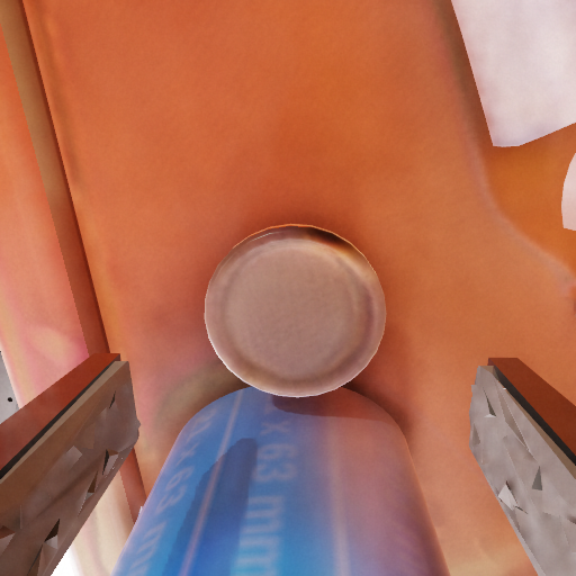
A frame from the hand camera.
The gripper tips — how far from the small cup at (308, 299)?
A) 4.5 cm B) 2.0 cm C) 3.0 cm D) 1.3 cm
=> C
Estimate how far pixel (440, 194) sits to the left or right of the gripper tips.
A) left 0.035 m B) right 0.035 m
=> B
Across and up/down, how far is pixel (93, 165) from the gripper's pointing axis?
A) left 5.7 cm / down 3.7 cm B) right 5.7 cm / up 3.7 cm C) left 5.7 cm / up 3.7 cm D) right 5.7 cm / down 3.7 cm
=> C
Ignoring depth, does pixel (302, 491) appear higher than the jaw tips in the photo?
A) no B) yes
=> A
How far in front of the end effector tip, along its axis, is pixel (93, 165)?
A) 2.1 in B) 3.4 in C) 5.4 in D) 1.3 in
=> A
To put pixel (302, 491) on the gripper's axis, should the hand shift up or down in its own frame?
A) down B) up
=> A
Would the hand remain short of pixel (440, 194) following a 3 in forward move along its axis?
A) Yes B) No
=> B
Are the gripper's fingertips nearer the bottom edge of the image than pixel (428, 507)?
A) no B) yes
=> A
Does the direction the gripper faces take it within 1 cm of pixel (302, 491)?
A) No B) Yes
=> A
